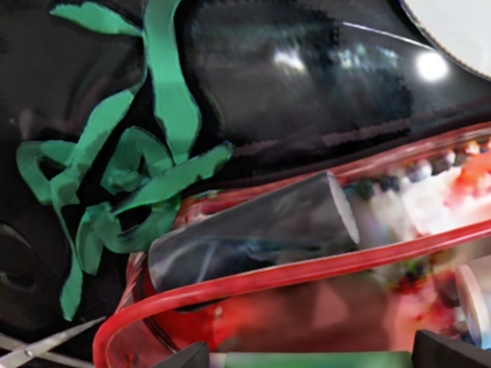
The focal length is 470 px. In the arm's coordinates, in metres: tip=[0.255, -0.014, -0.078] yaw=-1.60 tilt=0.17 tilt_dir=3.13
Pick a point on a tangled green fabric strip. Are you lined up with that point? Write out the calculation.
Tangled green fabric strip: at (94, 232)
Where the gripper would land: (309, 323)
Error right in the image ≈ -0.060 m
Error up in the image ≈ 0.025 m
Image right, in the arm's axes = (cos(yaw), sin(yaw)) = (cos(-1.60), sin(-1.60)) = (-0.029, -1.000)
Image up, in the arm's axes = (-sin(yaw), cos(yaw)) = (1.000, -0.029)
Move = error right · image right + error up · image up = -0.060 · (-0.029, -1.000) + 0.025 · (1.000, -0.029) = (0.027, 0.059) m
Goal = tip + move = (0.255, -0.014) + (0.027, 0.059) = (0.282, 0.045) m
Distance to move = √(0.027² + 0.059²) = 0.065 m
Lined up (within 0.02 m)? 0.065 ≥ 0.02, so no
